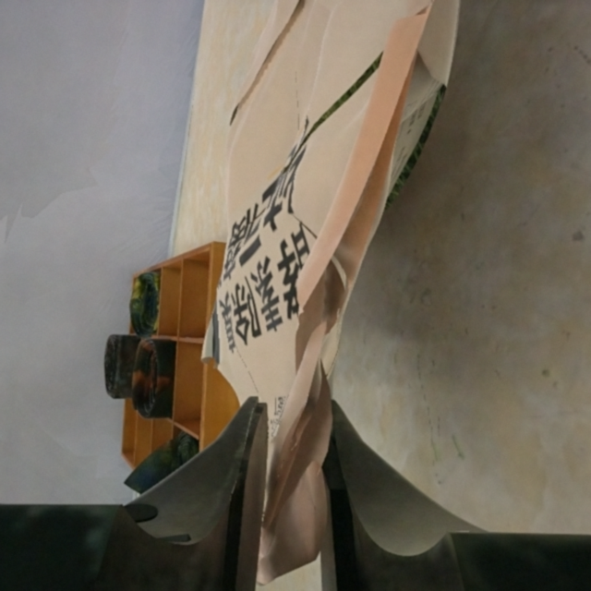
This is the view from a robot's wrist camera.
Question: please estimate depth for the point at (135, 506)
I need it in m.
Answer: 0.075 m.

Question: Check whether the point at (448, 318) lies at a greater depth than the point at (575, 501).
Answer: Yes.

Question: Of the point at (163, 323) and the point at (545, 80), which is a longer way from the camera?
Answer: The point at (163, 323).

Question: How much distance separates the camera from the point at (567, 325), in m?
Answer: 0.217 m.

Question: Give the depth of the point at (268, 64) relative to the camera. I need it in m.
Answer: 0.219 m.

